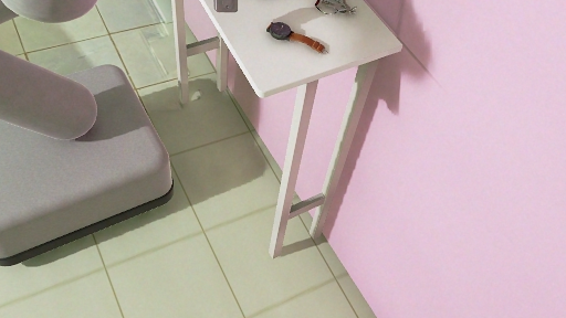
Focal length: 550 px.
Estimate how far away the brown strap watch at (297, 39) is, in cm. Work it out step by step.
Real span ≈ 12.2 cm
Edge pixels: (268, 25), (322, 52)
Span in the image = √((322 − 268)² + (52 − 25)²) = 60 px
Depth = focal length × real span / span in the image = 550 × 12.2 / 60 = 111.8 cm
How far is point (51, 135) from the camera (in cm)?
156.3
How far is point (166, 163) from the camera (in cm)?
169.7
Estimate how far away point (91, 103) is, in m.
1.601
